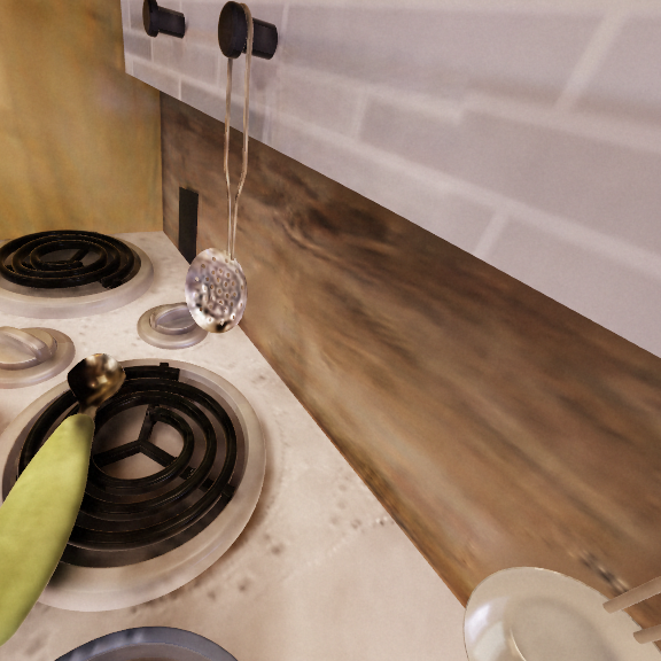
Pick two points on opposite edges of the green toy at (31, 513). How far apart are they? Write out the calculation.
True size ~ 2.9 cm
Edges: (5, 499), (70, 534)
Size in pixels = sqrt((70 - 5)**2 + (534 - 499)**2) = 74 px
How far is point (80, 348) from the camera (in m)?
0.236
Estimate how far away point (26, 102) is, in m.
0.279
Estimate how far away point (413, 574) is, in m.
0.164
